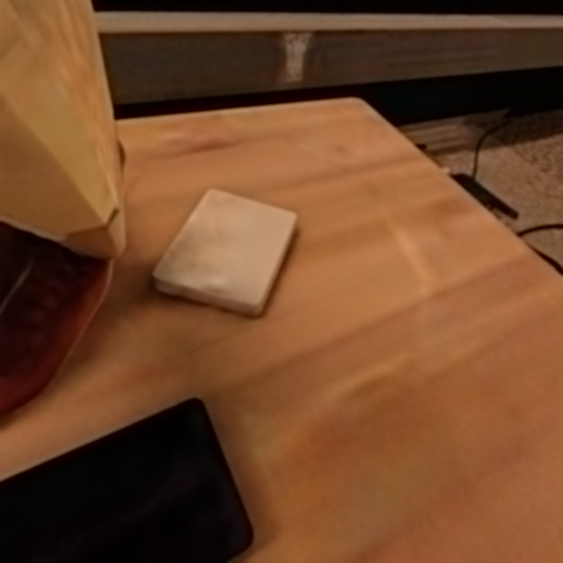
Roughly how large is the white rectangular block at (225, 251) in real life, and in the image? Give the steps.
Real size ≈ 7.5 cm
Opposite edges: (176, 237), (278, 267)
Size in the image = √((278 − 176)² + (267 − 237)²) = 106 px
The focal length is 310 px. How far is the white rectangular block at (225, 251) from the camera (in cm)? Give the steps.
Distance = focal length × real size / size in the image = 310 × 7.5 / 106 = 21.9 cm
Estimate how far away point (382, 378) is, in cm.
19.6
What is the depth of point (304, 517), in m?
0.151
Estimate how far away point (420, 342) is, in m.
0.215
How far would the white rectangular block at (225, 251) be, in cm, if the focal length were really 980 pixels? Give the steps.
Distance = focal length × real size / size in the image = 980 × 7.5 / 106 = 69.3 cm
